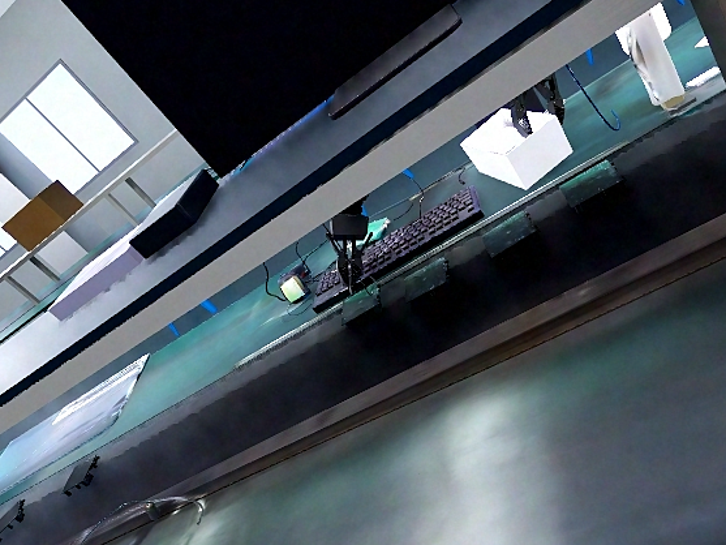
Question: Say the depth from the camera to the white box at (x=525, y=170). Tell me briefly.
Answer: Roughly 113.6 centimetres from the viewpoint.

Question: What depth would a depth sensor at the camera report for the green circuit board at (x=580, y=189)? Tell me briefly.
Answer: The depth is 100.3 centimetres.

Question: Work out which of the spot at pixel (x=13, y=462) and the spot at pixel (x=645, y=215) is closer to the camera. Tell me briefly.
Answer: The spot at pixel (x=645, y=215) is the nearer one.

